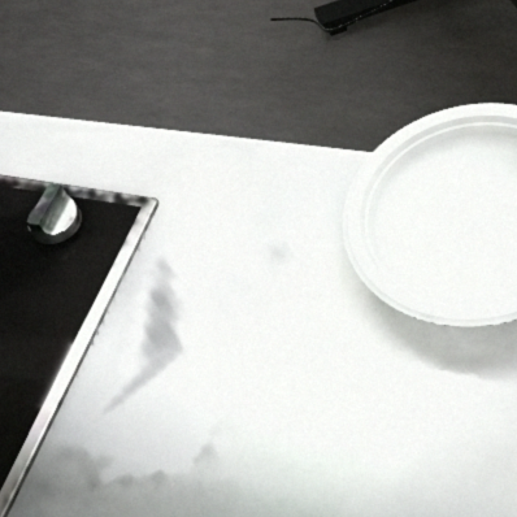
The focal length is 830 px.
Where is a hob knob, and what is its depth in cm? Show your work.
Position in the image: (44, 218)
Edge pixels: (39, 242), (70, 196)
Size in the image = sqrt((70 - 39)^2 + (242 - 196)^2) = 55 px
Actual size ≈ 4.1 cm
Distance = focal length * actual size / size in the image = 830 * 4.1 / 55 = 61.9 cm
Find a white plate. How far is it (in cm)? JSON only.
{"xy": [486, 229], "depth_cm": 54.7}
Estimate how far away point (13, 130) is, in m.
0.715
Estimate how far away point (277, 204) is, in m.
0.622
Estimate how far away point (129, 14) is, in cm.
223.7
